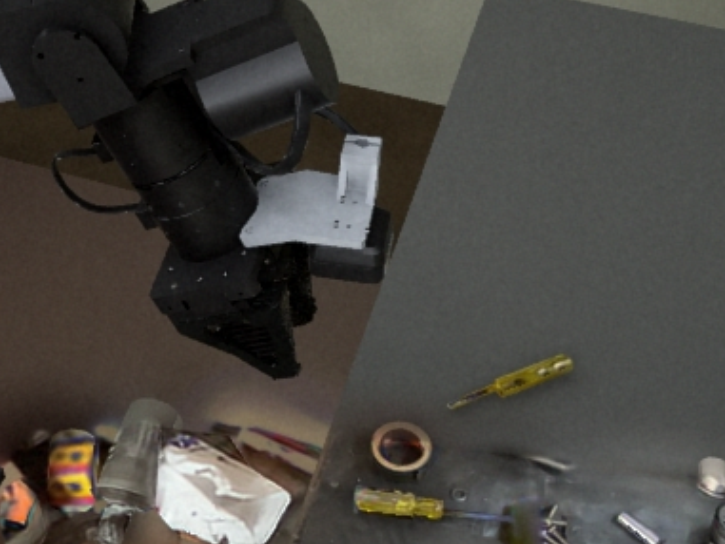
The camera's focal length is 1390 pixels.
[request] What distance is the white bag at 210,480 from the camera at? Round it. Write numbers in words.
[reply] Two hundred twenty-six centimetres
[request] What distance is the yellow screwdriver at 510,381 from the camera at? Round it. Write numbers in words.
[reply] One hundred fifteen centimetres
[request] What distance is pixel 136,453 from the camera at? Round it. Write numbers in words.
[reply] Two hundred twenty-eight centimetres
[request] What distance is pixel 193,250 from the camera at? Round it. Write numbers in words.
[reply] Seventy-five centimetres
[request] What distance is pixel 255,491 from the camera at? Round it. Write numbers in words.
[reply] Two hundred twenty-six centimetres
